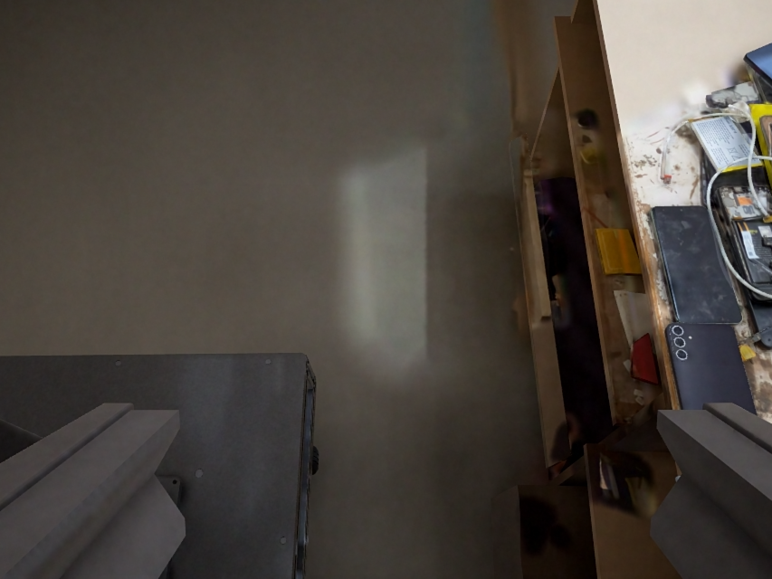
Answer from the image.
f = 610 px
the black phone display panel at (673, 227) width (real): 7.4cm
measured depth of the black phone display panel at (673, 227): 71.9cm
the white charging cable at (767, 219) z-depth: 70.0cm
